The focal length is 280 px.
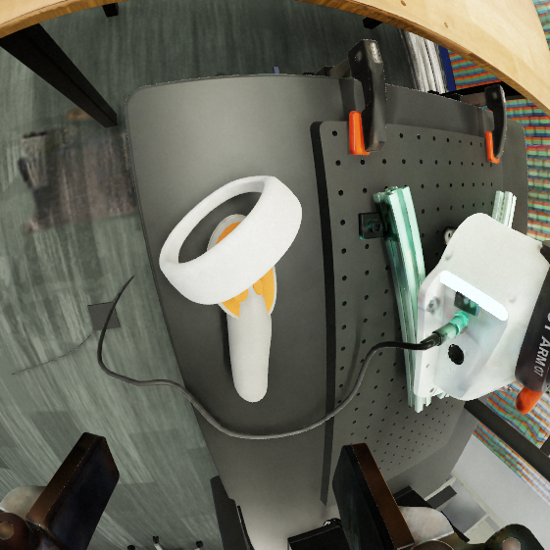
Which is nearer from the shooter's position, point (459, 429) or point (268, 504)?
point (268, 504)

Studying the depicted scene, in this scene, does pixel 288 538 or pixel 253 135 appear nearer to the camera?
pixel 253 135

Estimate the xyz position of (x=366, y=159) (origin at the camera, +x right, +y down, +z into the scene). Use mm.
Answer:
(82, -101, 228)

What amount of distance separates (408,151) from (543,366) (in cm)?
22.6

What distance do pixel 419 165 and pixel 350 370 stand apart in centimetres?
22.5

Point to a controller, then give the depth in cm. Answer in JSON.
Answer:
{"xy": [273, 224], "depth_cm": 14.3}

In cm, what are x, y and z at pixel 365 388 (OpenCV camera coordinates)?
(10.9, 13.5, 31.0)

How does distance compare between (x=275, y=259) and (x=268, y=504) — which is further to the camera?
(x=268, y=504)

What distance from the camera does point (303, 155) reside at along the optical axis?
221 mm

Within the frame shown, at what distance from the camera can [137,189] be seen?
18.9cm

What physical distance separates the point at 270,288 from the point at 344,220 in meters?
0.091

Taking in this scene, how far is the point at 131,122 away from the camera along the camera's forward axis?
0.563 ft

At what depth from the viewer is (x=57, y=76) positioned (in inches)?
11.77

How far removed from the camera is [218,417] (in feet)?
0.902

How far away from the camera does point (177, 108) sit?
0.180 m

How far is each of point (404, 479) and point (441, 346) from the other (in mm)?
515

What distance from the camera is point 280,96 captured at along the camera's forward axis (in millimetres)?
200

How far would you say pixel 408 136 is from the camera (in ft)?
0.771
